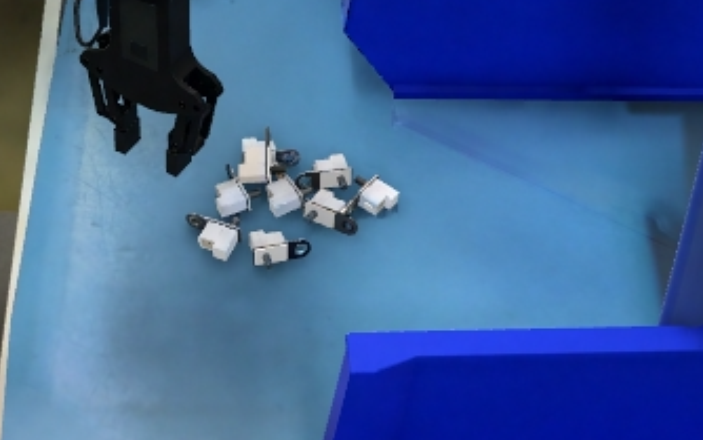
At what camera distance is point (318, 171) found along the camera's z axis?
52.91 inches

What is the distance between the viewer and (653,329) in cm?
103.9

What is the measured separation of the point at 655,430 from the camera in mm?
1083

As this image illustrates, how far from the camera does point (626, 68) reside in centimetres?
142.5

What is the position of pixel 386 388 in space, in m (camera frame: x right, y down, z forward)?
(0.019, 0.092, 1.025)

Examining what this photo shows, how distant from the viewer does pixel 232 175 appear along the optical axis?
4.401 ft

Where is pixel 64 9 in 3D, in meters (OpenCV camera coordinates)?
(-0.225, -0.165, 1.486)

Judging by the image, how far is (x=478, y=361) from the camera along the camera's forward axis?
1022 millimetres

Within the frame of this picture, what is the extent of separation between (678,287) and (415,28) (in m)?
0.43

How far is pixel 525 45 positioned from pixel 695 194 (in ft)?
1.45

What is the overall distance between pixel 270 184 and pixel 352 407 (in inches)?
13.43

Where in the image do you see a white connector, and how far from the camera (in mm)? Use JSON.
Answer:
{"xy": [257, 163], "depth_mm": 1337}

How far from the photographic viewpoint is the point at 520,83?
1432 mm

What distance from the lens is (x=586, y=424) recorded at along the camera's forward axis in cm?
107.4
